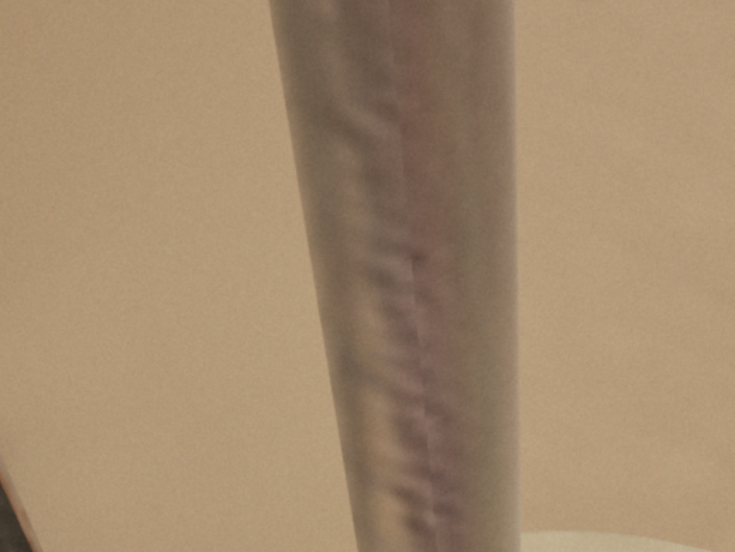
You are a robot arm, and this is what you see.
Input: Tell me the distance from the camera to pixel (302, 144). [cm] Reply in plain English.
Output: In camera coordinates, pixel (302, 144) has a depth of 16.6 cm.
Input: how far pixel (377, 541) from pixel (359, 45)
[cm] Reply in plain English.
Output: The segment joining pixel (377, 541) and pixel (359, 45) has a length of 9.1 cm.
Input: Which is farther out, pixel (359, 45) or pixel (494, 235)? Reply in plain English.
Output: Measured from the camera, the farther of pixel (359, 45) and pixel (494, 235) is pixel (494, 235).
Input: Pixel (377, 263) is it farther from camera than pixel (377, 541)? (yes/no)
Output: no
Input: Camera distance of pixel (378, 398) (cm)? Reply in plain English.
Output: Pixel (378, 398) sits 19.3 cm from the camera.
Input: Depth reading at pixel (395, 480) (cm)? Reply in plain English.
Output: The distance from the camera to pixel (395, 480) comes out to 20.6 cm.
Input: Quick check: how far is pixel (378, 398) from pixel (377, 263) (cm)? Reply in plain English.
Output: The vector from pixel (378, 398) to pixel (377, 263) has a length of 2.5 cm.
